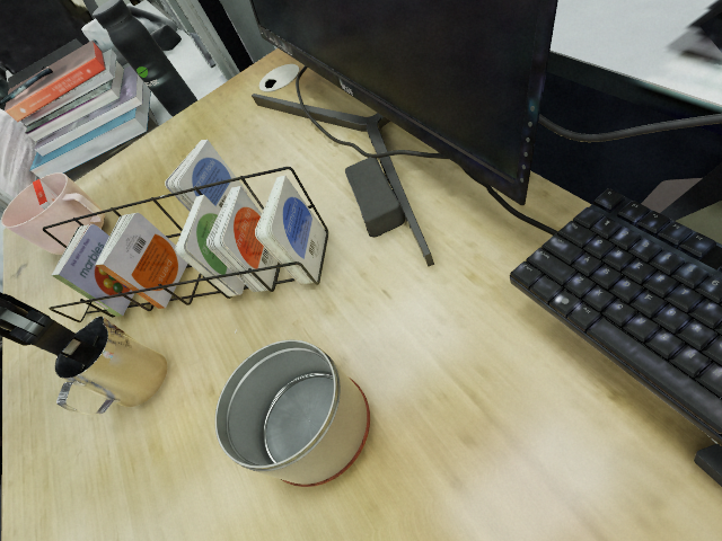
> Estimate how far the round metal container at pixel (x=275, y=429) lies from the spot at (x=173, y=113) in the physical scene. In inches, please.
38.2
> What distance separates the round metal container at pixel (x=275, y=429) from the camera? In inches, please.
15.3
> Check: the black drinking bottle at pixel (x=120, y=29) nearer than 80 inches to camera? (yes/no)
yes
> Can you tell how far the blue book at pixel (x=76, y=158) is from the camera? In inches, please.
41.4
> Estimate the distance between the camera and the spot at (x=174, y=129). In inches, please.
38.0
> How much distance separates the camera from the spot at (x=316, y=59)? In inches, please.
27.4
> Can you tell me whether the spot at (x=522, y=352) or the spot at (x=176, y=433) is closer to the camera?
spot at (x=522, y=352)
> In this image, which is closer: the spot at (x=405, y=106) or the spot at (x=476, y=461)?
spot at (x=476, y=461)
